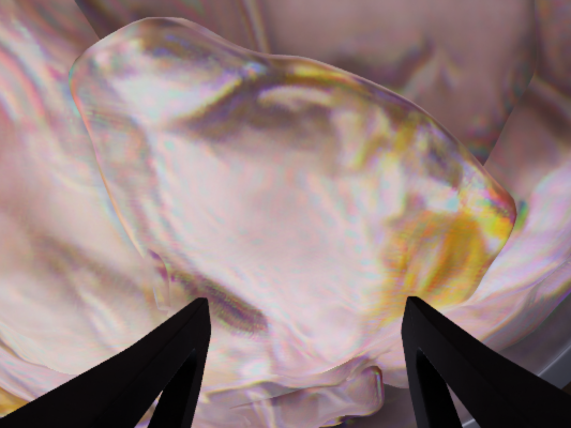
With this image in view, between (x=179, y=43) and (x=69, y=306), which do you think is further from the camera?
(x=69, y=306)

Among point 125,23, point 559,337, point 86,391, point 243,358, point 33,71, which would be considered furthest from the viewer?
point 559,337

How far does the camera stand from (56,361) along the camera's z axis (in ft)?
0.420

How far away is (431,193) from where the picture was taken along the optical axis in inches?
3.65

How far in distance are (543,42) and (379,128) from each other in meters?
0.072

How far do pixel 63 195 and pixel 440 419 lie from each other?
11.3 centimetres

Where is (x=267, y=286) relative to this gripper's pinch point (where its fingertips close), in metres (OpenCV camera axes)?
(-0.012, -0.005, 0.017)

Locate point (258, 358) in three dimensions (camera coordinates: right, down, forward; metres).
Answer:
(-0.010, 0.055, 0.142)

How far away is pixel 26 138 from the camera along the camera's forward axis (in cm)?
9.4

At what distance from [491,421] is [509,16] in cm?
11.6

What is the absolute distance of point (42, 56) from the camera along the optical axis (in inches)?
3.36

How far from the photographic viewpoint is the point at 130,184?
10.4cm

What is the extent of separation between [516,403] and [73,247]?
11.3 centimetres

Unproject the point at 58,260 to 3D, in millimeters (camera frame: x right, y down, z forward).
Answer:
(-65, 13, 109)

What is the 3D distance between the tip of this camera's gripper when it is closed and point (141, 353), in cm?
5.0

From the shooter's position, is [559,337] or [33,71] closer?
[33,71]

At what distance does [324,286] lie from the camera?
0.119 m

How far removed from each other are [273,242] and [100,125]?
0.182 feet

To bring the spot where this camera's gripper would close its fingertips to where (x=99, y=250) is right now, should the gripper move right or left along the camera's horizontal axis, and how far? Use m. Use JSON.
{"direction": "left", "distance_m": 0.061}

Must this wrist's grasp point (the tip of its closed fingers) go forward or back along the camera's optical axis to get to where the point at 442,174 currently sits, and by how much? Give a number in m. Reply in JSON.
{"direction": "back", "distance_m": 0.019}

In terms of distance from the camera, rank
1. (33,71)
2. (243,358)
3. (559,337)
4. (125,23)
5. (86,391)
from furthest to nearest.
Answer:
1. (559,337)
2. (243,358)
3. (125,23)
4. (33,71)
5. (86,391)

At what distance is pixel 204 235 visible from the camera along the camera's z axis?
115mm

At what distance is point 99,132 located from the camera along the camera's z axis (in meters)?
0.096

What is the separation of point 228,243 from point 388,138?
5.7 cm

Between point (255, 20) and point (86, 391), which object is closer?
point (86, 391)

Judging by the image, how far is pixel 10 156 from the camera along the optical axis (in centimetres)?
9.6

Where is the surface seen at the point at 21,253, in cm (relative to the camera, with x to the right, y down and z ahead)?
(-7.3, 1.1, 10.5)
